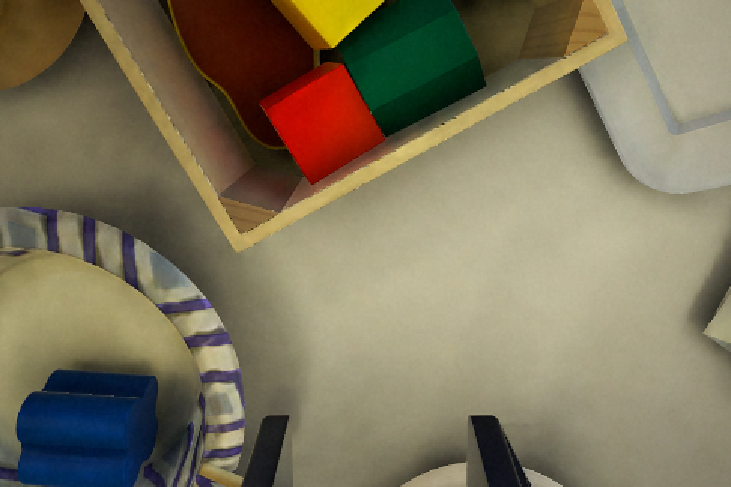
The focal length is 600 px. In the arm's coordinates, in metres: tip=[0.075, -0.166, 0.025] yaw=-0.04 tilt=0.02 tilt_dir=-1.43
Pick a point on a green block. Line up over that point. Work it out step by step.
Green block: at (432, 56)
Spot straight below the gripper: (379, 279)
Error right in the picture ≈ 0.016 m
Error up in the picture ≈ 0.090 m
Picture right, in the arm's axes = (cos(yaw), sin(yaw)) = (cos(-0.04), sin(-0.04)) = (0.999, -0.040)
Picture up, in the arm's axes = (-sin(yaw), cos(yaw)) = (0.040, 0.999)
Move = error right × picture right + error up × picture up = 0.016 × (0.999, -0.040) + 0.090 × (0.040, 0.999) = (0.020, 0.089) m
Goal = tip + move = (0.075, -0.166) + (0.020, 0.089) = (0.095, -0.077) m
Length of the move = √(0.020² + 0.089²) = 0.091 m
Lined up already (within 0.02 m)? 0.091 ≥ 0.02, so no
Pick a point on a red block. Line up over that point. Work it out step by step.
Red block: at (342, 133)
Spot straight below the gripper: (379, 279)
Error right in the picture ≈ -0.013 m
Error up in the picture ≈ 0.066 m
Picture right, in the arm's axes = (cos(yaw), sin(yaw)) = (cos(-0.04), sin(-0.04)) = (0.999, -0.040)
Picture up, in the arm's axes = (-sin(yaw), cos(yaw)) = (0.040, 0.999)
Move = error right × picture right + error up × picture up = -0.013 × (0.999, -0.040) + 0.066 × (0.040, 0.999) = (-0.010, 0.066) m
Goal = tip + move = (0.075, -0.166) + (-0.010, 0.066) = (0.065, -0.100) m
Length of the move = √((-0.010)² + 0.066²) = 0.067 m
Lined up already (within 0.02 m)? 0.067 ≥ 0.02, so no
